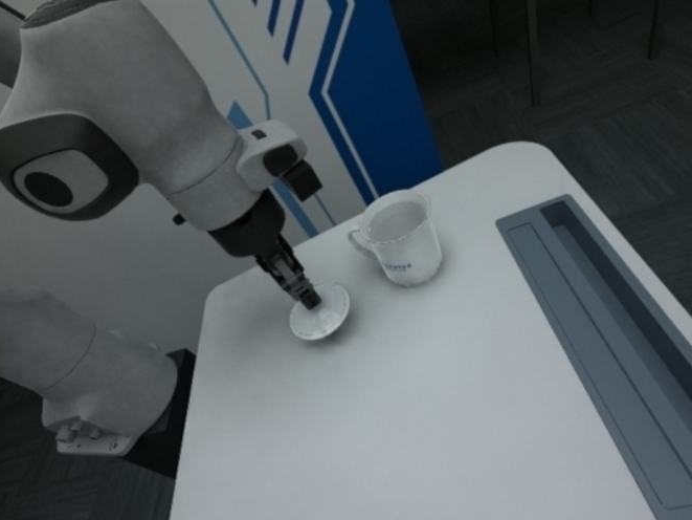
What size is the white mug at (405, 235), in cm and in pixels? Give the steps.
Physical size ≈ 12.0 cm
Edge pixels: (369, 204), (439, 264)
Size in pixels = √((439 - 369)² + (264 - 204)²) = 92 px
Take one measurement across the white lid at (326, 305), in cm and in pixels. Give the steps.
Physical size ≈ 9.0 cm
Edge pixels: (294, 334), (346, 289)
Size in pixels = √((346 - 294)² + (334 - 289)²) = 69 px
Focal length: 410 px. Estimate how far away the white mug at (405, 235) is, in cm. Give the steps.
Depth = focal length · physical size / size in pixels = 410 · 12.0 / 92 = 53.5 cm
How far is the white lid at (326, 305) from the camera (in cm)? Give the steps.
Depth = focal length · physical size / size in pixels = 410 · 9.0 / 69 = 53.5 cm
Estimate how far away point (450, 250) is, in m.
0.56
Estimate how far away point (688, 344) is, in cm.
37.3
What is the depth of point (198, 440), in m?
0.54
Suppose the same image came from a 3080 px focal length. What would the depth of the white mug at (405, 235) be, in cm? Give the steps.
Depth = focal length · physical size / size in pixels = 3080 · 12.0 / 92 = 401.7 cm
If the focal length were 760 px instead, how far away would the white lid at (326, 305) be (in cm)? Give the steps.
Depth = focal length · physical size / size in pixels = 760 · 9.0 / 69 = 99.1 cm
